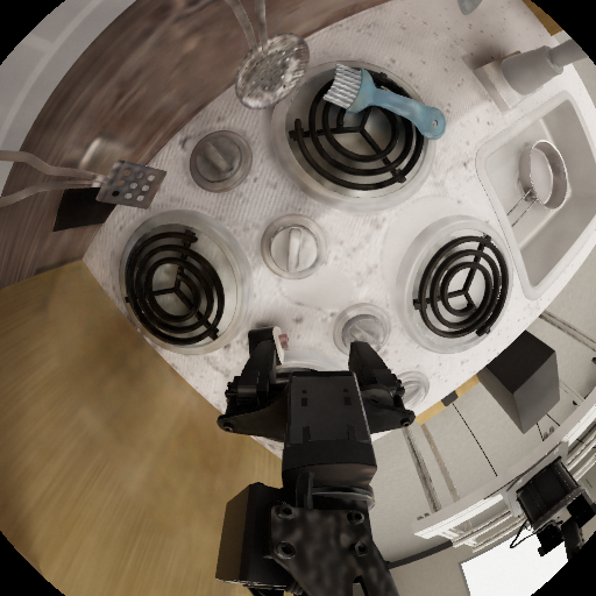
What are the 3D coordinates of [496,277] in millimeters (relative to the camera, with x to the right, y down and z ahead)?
(184, -19, 192)

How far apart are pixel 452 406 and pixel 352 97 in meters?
1.312

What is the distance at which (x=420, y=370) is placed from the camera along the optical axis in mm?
243

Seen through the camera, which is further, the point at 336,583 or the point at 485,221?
the point at 485,221

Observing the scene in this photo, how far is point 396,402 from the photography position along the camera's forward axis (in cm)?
12.8

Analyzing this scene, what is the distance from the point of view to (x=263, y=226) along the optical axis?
202mm

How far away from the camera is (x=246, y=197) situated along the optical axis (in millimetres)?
195

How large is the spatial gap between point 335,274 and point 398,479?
5.253 ft

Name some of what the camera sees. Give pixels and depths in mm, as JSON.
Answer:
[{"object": "light blue utensil", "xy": [346, 90], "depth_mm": 145}, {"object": "silver metal pan", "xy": [539, 183], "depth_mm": 227}, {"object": "silver hanging skimmer", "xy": [288, 79], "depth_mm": 112}, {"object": "stove knob", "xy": [221, 165], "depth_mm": 170}, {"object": "grey hanging slotted turner", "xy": [112, 178], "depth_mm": 106}]

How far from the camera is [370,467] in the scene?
6.7cm

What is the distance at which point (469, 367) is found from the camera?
0.242m

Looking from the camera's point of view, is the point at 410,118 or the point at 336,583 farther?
the point at 410,118

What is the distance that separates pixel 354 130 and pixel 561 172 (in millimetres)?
337

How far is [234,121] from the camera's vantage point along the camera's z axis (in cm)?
17.4

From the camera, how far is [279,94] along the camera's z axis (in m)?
0.119

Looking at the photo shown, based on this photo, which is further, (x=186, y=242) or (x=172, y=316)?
(x=172, y=316)

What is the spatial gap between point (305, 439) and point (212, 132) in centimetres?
22.1

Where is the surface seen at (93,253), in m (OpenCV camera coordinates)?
(-0.213, -0.047, 0.210)
